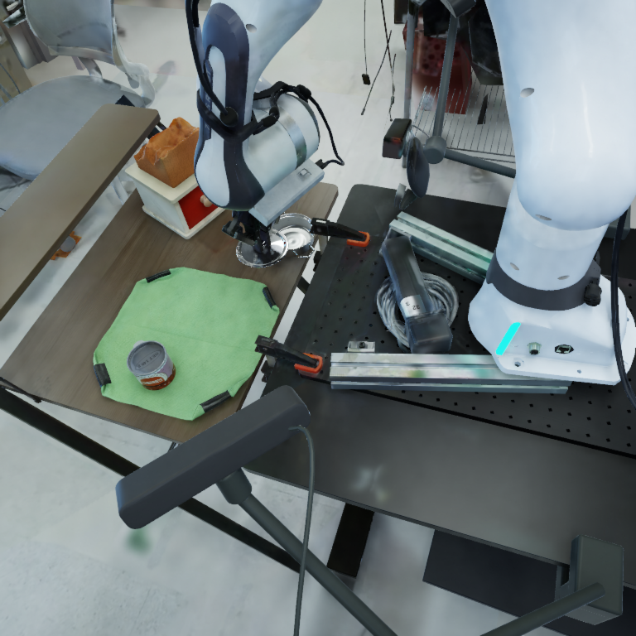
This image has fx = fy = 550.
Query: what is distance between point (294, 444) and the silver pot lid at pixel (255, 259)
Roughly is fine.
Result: Approximately 37 cm
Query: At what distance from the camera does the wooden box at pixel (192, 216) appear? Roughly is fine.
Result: Approximately 111 cm
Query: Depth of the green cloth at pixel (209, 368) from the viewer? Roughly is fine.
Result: Approximately 94 cm
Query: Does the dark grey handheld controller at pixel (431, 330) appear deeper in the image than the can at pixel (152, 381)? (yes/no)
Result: No
